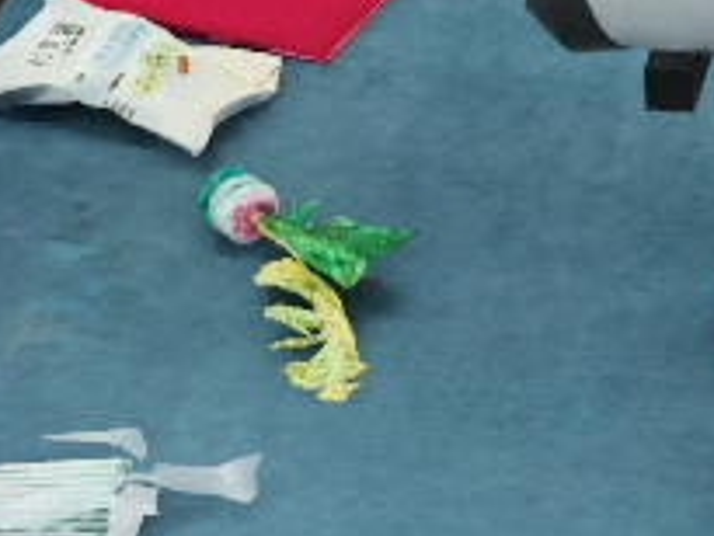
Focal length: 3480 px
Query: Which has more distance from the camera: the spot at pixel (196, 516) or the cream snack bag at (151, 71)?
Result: cream snack bag at (151, 71)
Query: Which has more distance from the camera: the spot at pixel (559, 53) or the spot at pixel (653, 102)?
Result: spot at pixel (559, 53)
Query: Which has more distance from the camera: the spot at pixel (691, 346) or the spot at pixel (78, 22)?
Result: spot at pixel (78, 22)
